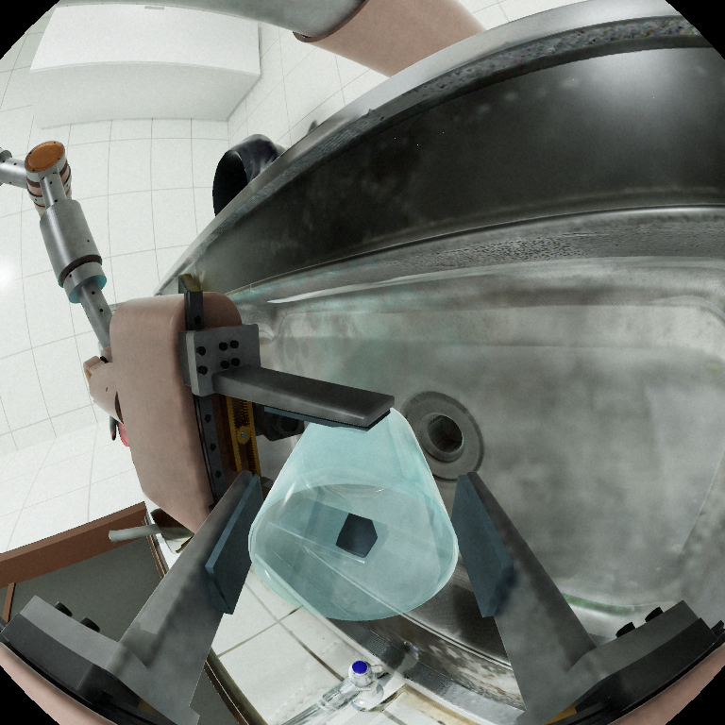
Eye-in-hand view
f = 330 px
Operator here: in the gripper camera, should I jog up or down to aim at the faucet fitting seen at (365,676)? down
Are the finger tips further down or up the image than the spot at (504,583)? up
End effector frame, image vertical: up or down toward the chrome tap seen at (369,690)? down
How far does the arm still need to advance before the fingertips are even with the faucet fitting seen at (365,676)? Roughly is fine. roughly 5 cm
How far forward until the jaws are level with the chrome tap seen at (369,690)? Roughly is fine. roughly 5 cm
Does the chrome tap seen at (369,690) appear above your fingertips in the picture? no
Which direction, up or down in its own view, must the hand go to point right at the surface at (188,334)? up
